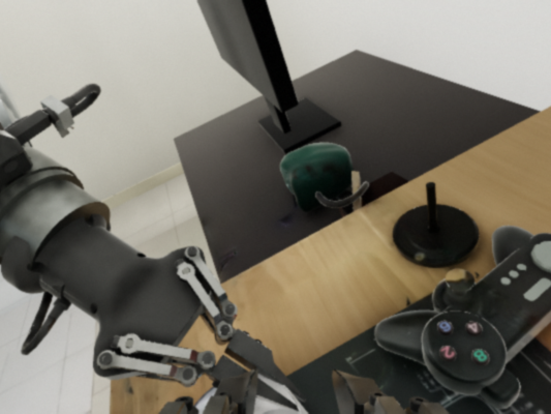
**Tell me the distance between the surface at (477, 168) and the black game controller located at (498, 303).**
21.5cm

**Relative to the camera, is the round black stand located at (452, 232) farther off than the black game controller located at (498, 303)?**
Yes

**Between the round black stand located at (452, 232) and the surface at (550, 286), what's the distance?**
10.5cm

